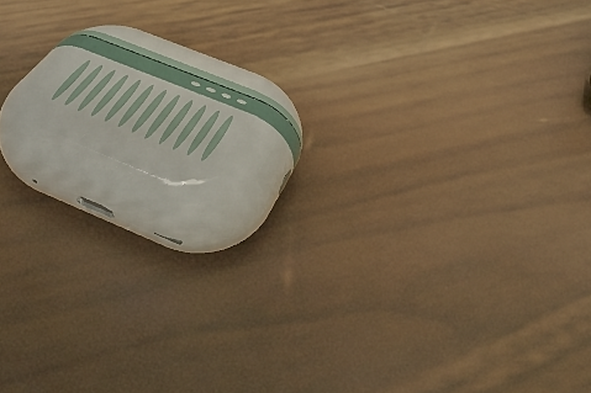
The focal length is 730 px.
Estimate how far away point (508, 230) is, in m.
0.161
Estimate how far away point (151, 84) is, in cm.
14.9
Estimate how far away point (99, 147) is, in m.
0.138
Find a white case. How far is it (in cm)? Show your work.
Position in the image: (167, 174)
Edges: (23, 78), (281, 190)
Span in pixels = sqrt((281 - 23)^2 + (190 - 78)^2) = 281 px
True span ≈ 5.7 cm
Distance from the camera = focal length * true span / span in pixels = 730 * 5.7 / 281 = 14.8 cm
